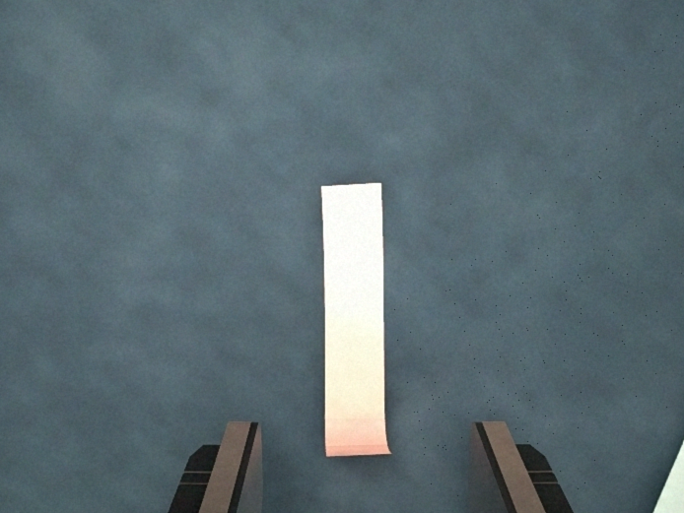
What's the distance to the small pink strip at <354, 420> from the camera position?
roughly 194 mm
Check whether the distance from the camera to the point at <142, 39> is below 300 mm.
yep
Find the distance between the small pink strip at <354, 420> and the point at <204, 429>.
roughly 39 mm
